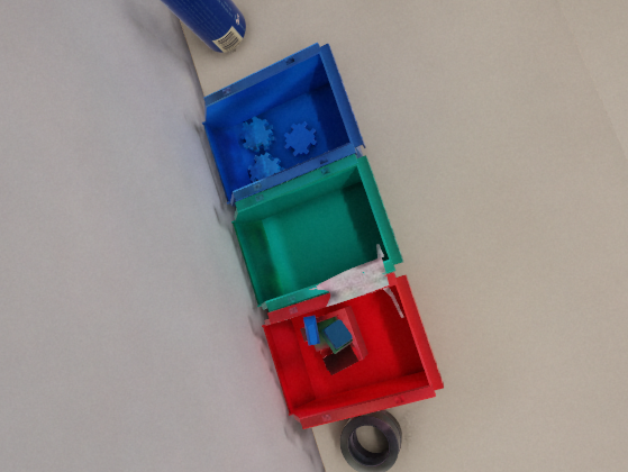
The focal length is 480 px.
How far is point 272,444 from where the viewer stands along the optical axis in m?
0.453

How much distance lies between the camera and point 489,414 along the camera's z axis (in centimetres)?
50.0

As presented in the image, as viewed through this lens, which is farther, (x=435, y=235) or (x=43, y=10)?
(x=435, y=235)

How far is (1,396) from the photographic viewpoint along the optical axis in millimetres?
215

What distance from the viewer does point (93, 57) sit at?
1.343 feet

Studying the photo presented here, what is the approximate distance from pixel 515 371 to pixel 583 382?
0.209 ft

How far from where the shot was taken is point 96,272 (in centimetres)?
30.9

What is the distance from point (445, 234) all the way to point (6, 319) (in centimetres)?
42.0

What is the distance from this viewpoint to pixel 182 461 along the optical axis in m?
0.318

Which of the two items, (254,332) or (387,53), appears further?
(387,53)

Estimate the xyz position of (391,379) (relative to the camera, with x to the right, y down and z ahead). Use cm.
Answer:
(8.6, 16.1, 52.6)

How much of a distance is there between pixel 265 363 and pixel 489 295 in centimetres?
25.0

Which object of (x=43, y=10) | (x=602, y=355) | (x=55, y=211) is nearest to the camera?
(x=55, y=211)

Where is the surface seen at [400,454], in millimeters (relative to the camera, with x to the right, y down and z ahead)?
(96, 244, 520)

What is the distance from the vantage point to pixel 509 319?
50.3 cm

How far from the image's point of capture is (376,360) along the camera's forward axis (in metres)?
0.531

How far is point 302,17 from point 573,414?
1.745 feet
